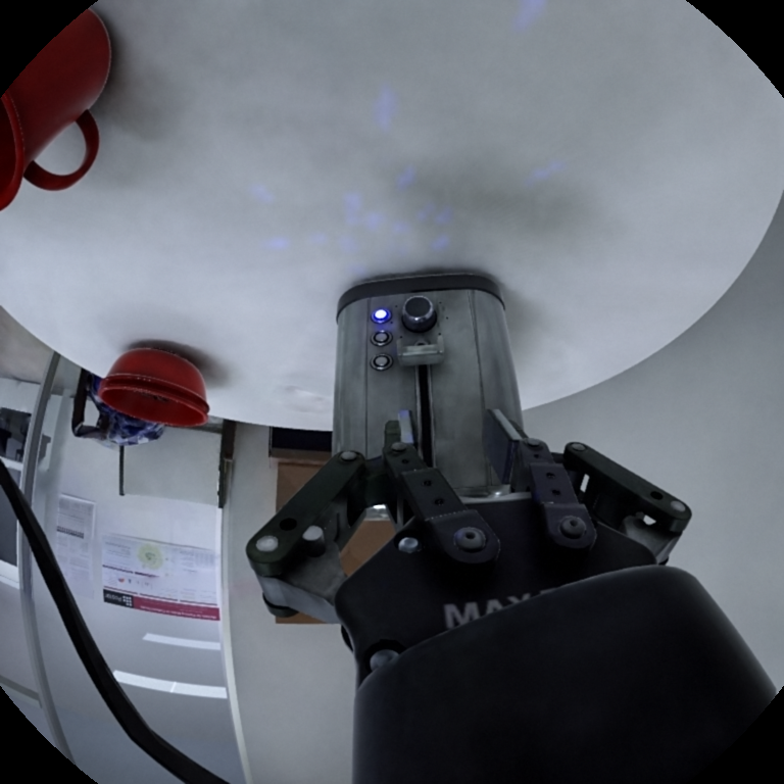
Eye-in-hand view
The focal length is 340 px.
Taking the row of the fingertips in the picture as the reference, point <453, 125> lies above it.
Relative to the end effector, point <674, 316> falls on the right.
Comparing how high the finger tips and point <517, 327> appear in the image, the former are lower.
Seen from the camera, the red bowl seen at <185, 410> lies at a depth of 17.6 inches.
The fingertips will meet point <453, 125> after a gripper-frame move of 0.2 inches to the right, 6.5 inches up and 1.2 inches forward.
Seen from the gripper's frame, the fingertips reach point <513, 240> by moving 2.6 inches to the right, 4.2 inches up and 3.9 inches forward.
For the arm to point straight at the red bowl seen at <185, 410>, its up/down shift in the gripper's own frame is 4.0 inches down.
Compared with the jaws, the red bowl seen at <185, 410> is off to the left.
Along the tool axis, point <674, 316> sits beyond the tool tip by 6.2 inches.
